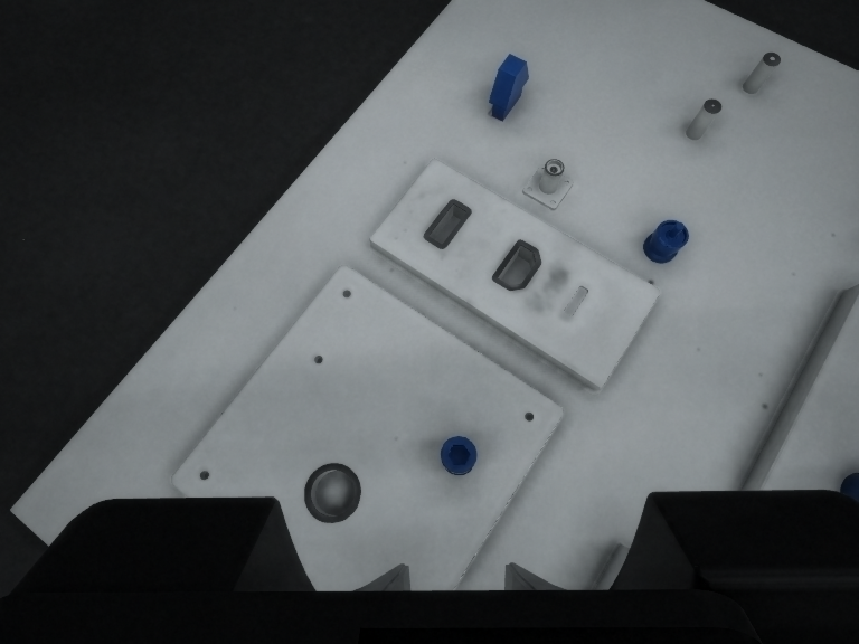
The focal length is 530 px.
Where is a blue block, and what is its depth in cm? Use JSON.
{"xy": [506, 85], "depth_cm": 23.8}
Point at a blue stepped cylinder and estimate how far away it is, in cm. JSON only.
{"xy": [667, 235], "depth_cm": 22.1}
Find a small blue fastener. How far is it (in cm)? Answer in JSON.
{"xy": [454, 451], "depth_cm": 19.0}
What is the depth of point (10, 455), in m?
0.22
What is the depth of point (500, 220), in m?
0.23
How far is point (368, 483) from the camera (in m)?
0.20
